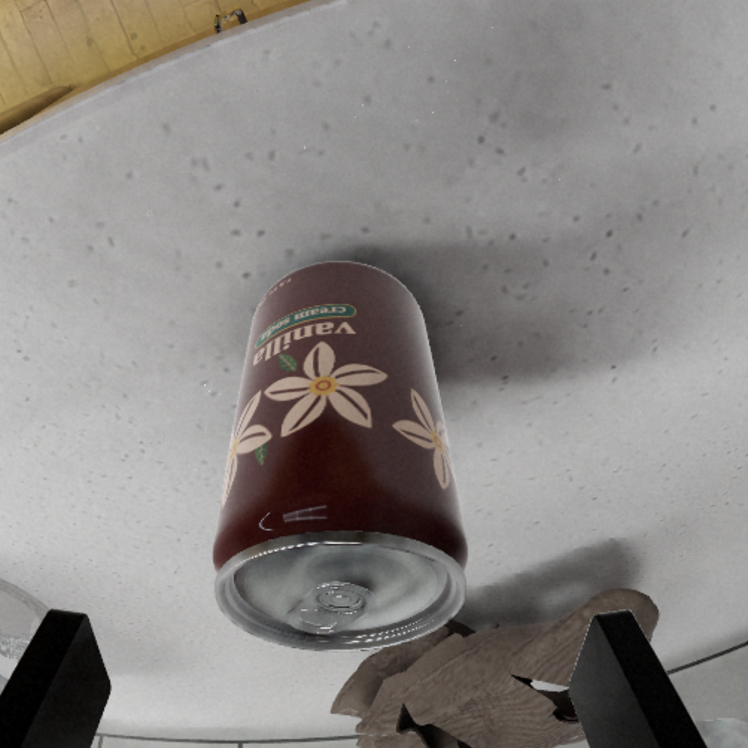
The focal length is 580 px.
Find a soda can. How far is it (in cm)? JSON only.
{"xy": [336, 566], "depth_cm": 11.0}
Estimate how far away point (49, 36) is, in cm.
88.9
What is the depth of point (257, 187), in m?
0.170
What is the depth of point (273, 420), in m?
0.127
